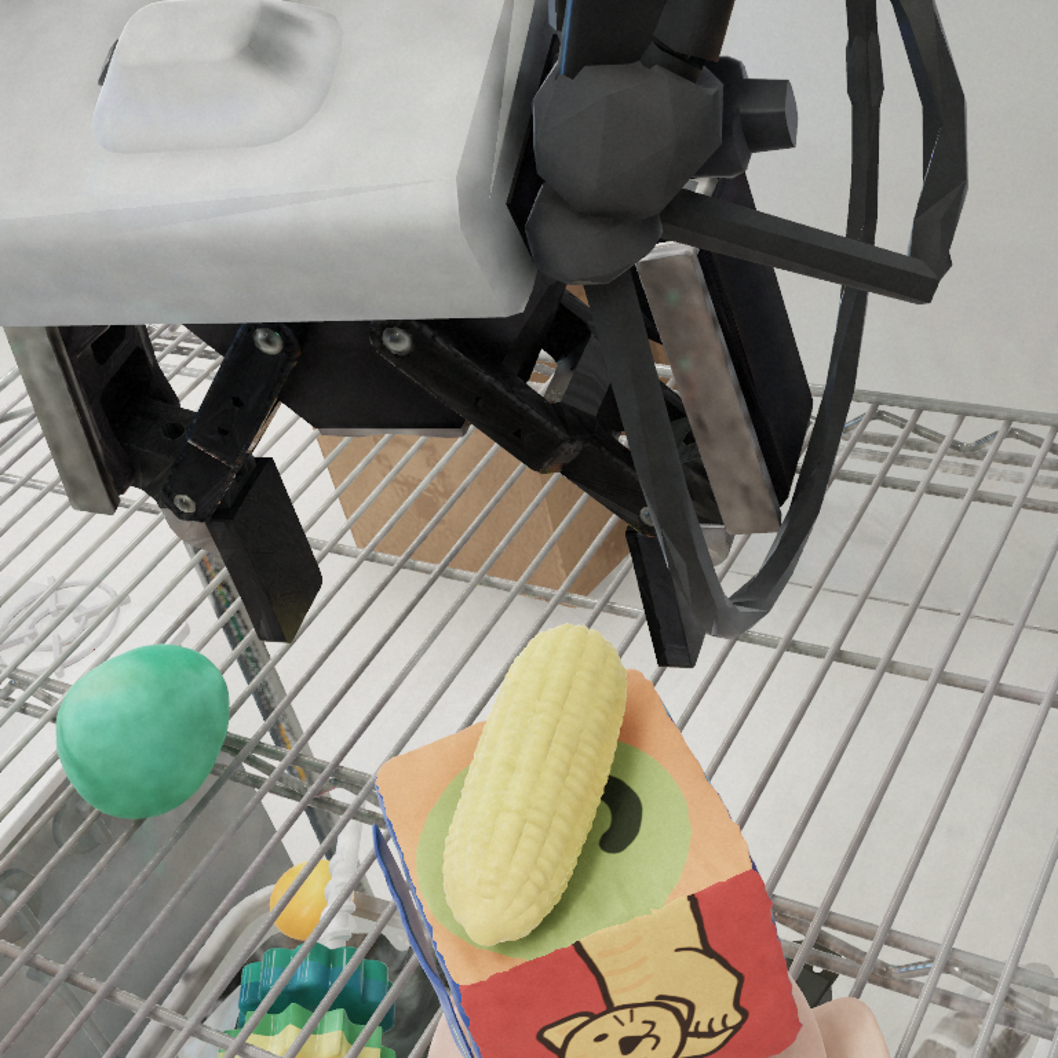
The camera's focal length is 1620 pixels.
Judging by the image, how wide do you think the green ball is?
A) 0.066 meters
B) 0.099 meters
A)
